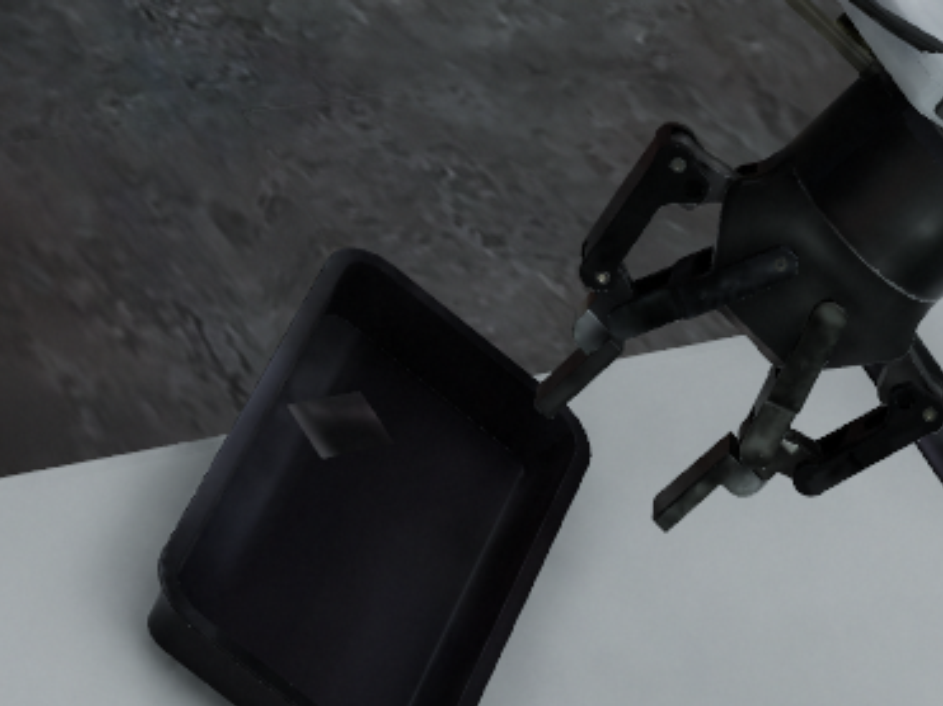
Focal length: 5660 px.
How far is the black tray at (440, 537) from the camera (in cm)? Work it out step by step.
Real size ≈ 12.3 cm
Edges: (222, 444), (520, 613)
Size in pixels = √((520 - 222)² + (613 - 444)²) = 343 px
Distance = focal length · real size / size in pixels = 5660 · 12.3 / 343 = 203.0 cm
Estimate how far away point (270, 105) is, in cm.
350.0
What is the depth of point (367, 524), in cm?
197.6
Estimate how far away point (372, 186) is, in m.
3.518
